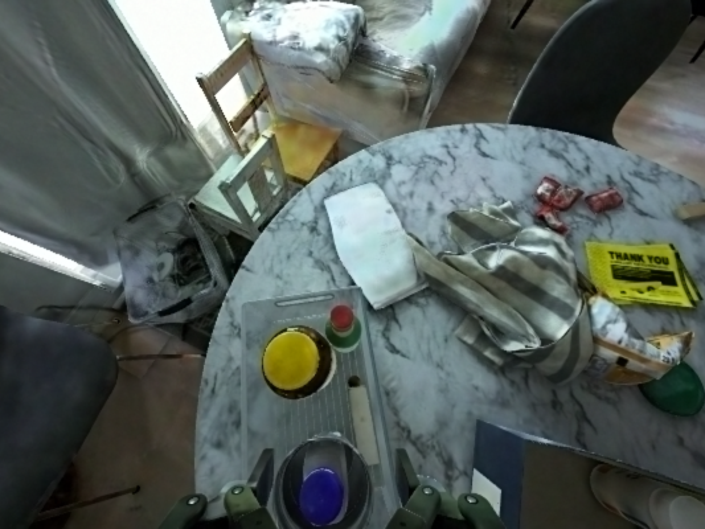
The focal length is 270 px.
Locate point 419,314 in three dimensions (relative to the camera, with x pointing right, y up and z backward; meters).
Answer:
(0.110, -0.082, -0.457)

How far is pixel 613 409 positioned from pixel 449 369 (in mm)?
233

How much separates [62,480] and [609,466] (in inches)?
60.95

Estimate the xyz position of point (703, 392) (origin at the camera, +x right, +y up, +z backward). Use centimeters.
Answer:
(50.3, -18.4, -41.4)

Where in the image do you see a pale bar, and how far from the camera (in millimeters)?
(360, 417), 383 millimeters

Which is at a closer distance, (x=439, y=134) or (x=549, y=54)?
(x=439, y=134)

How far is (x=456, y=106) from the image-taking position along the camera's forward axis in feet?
5.49

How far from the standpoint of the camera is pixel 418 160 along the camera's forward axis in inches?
22.62

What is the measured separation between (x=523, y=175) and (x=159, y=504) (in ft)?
4.93

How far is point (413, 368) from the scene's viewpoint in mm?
425

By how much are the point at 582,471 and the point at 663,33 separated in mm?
1140

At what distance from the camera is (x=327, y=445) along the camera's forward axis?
0.30 meters

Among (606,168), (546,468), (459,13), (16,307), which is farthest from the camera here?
(459,13)

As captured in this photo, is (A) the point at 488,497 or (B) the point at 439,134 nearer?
(A) the point at 488,497

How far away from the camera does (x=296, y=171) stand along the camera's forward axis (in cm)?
120.1

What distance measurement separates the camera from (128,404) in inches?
41.61

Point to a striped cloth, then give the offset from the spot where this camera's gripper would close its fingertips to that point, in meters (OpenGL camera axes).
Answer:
[521, 274], offset (0.266, 0.114, -0.239)

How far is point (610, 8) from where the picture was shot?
0.71 metres

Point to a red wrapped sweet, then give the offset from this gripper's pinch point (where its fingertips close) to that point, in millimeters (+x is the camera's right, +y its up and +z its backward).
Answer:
(545, 217), offset (361, 214, -327)

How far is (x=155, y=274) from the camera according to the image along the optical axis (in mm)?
1142
